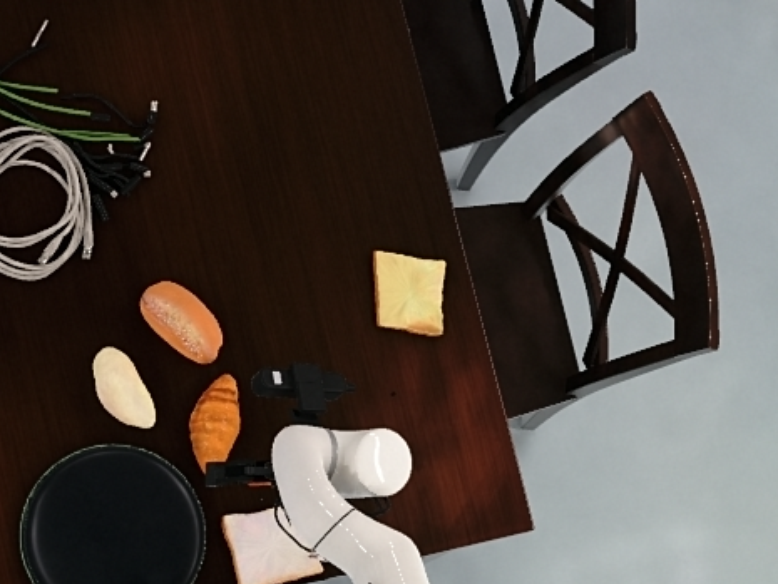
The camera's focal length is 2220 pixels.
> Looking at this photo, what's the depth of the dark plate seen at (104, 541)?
approximately 3.1 m
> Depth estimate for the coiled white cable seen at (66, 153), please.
approximately 3.2 m
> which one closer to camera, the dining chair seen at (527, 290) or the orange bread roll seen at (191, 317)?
the orange bread roll
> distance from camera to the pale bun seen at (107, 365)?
approximately 3.1 m
